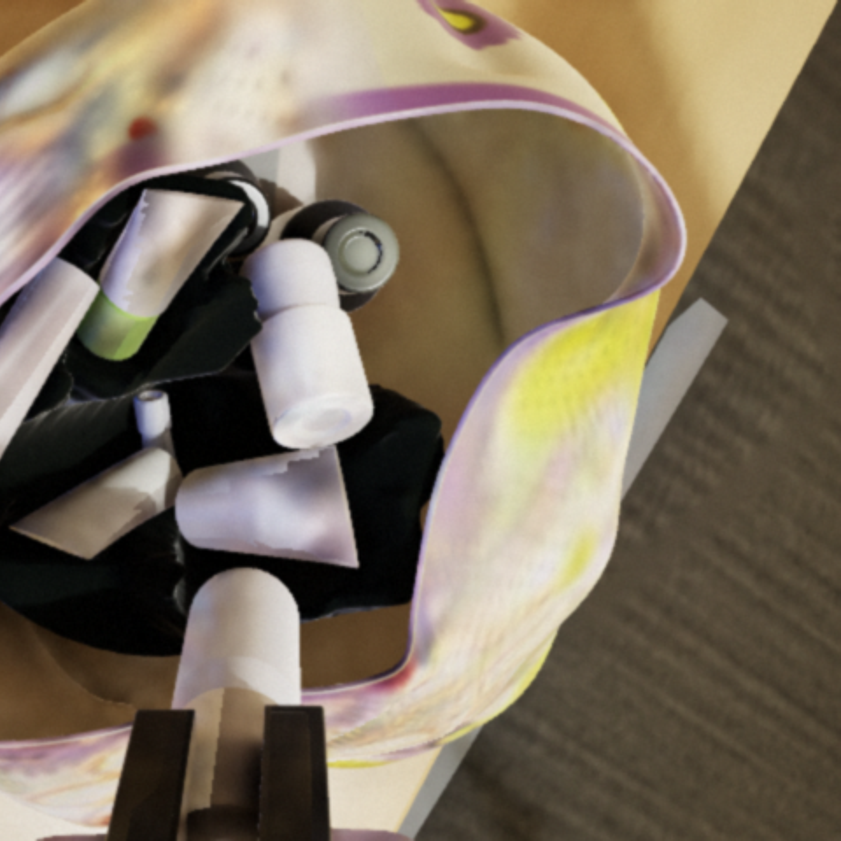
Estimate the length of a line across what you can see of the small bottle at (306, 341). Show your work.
True size ≈ 2.1 cm
Endpoints: (252, 355), (351, 330)
Apparent size = √((351 − 252)² + (355 − 330)²) = 102 px
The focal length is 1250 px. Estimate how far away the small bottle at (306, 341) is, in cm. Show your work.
Depth = focal length × true size ÷ apparent size = 1250 × 2.1 ÷ 102 = 25.7 cm
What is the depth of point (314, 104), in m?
0.225
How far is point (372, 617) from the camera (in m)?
0.344
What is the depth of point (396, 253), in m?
0.279
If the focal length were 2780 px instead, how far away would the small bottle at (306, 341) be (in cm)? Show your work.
Depth = focal length × true size ÷ apparent size = 2780 × 2.1 ÷ 102 = 57.2 cm
